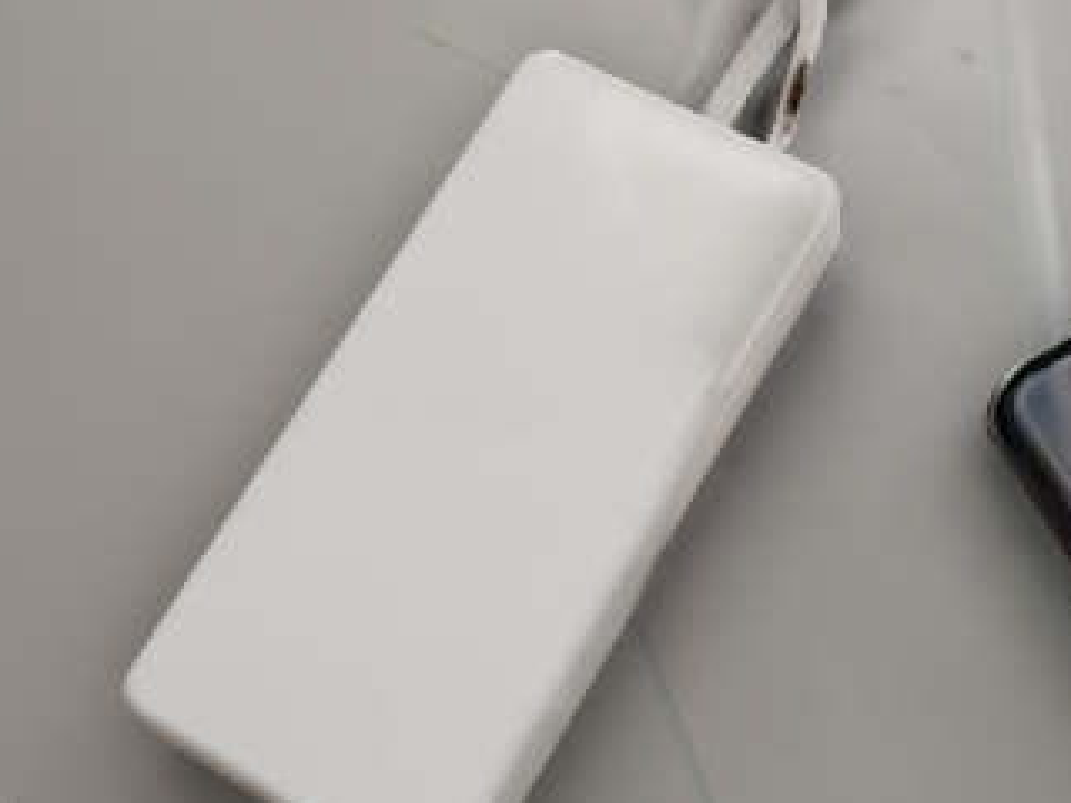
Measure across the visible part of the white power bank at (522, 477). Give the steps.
Actual size ~ 6.9 cm
Edge pixels: (328, 364), (662, 558)
Apparent size = sqrt((662 - 328)**2 + (558 - 364)**2) = 386 px
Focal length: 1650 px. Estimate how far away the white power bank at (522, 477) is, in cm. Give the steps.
Depth = focal length * actual size / apparent size = 1650 * 6.9 / 386 = 29.5 cm
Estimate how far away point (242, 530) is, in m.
0.287
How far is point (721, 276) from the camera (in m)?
0.292
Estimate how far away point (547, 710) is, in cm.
27.4
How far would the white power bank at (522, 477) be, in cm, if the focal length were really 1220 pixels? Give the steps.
Depth = focal length * actual size / apparent size = 1220 * 6.9 / 386 = 21.8 cm
